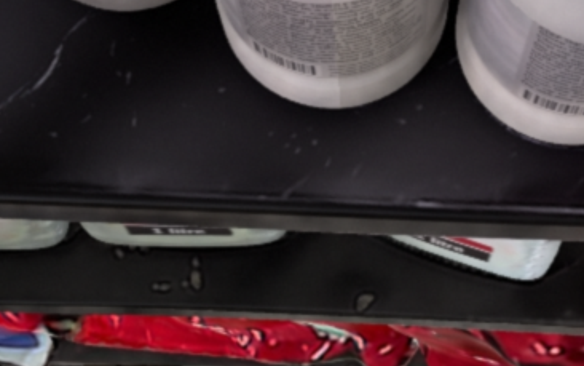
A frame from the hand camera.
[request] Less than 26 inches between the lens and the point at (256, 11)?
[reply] yes
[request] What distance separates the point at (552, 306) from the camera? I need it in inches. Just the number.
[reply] 30.3
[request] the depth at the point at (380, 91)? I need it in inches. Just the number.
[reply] 18.6
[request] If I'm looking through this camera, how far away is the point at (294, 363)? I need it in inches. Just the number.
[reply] 43.9
